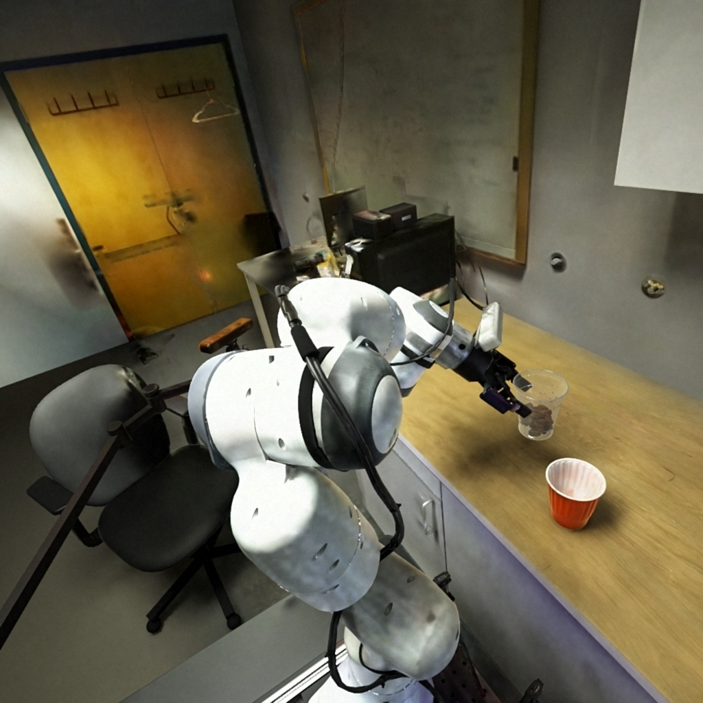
Can you estimate how far the transparent cup located at 545,412 is from the orange cup located at 568,499? Report lengths in centimetres. Tell me briefly.
They're about 15.8 cm apart.
Let me know the depth of the transparent cup located at 545,412. Report lengths in centimetres. Tell me briefly.
Close to 81.6 cm.
Compute the depth of the orange cup located at 568,499 in camera coordinates. Report lengths in centimetres. Tell me briefly.
Its depth is about 76.9 cm.
Tell me the distance from the camera to the surface at 193,477. Report lengths in centimetres. Tell me briefly.
It's 165.6 cm away.
Depth-wise, how much farther is the surface at 518,458 than the surface at 5,614? Report lengths in centimetres. Tell me briefly.
30.3 cm more distance.
Can you tell if the surface at 153,686 is closer to the camera than the surface at 630,659?
No.
